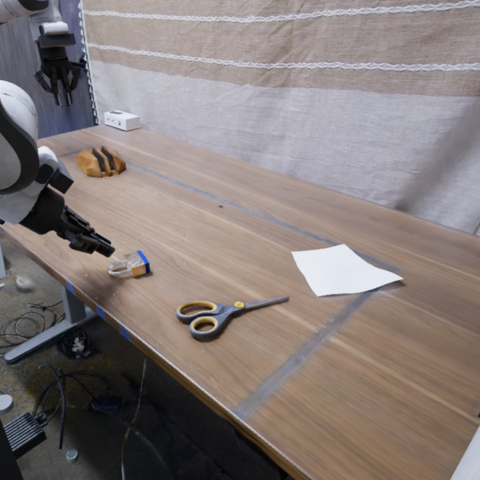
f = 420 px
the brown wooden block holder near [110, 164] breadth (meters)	0.140
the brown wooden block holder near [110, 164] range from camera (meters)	1.276
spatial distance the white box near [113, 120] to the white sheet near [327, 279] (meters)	1.146
